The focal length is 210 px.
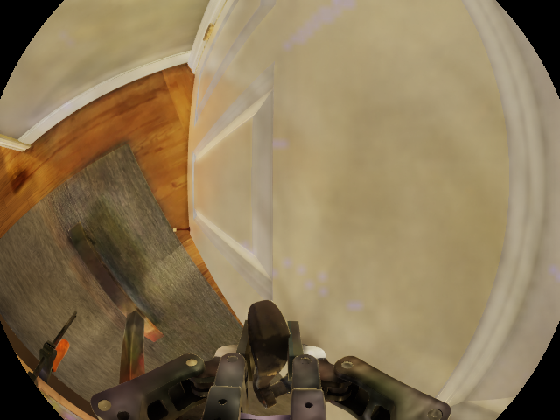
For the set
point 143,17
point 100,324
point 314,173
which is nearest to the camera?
point 314,173

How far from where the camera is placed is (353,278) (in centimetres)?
11.1

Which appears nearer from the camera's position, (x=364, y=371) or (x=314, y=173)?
(x=364, y=371)

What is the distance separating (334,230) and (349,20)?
0.140 metres

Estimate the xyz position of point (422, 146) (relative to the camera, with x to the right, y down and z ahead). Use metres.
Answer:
(0.061, -0.027, 0.072)

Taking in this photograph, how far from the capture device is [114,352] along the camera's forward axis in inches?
27.70

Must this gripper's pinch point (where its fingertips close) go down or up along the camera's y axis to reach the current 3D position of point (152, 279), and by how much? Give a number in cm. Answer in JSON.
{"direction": "down", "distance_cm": 25.6}

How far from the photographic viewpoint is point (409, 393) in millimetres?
45

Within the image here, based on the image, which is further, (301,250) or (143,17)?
(143,17)

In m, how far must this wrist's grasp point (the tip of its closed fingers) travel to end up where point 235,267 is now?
0.194

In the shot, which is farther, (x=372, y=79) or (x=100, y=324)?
(x=100, y=324)

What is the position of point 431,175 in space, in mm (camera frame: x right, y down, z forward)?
(64, -14, 70)

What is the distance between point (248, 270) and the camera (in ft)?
0.896

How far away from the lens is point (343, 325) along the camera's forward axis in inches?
4.60

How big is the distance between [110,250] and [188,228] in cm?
41.2

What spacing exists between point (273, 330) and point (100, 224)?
1003mm

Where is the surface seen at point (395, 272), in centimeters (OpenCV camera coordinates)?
(5.6, 3.0, 8.7)

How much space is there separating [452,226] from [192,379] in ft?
0.428

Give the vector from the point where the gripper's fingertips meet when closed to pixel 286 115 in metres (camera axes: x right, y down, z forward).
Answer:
(0.011, -0.161, 0.038)

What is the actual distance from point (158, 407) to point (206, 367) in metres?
0.034

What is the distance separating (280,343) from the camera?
9.8 cm

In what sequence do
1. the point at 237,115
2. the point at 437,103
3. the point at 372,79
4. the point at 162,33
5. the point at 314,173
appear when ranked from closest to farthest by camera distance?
1. the point at 437,103
2. the point at 372,79
3. the point at 314,173
4. the point at 237,115
5. the point at 162,33

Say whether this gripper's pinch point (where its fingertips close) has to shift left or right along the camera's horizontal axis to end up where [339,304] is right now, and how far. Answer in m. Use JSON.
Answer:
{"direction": "right", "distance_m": 0.044}

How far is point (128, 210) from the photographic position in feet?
2.496

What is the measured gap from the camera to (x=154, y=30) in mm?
437

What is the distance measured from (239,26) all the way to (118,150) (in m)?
0.785

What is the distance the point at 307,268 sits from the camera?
0.149m
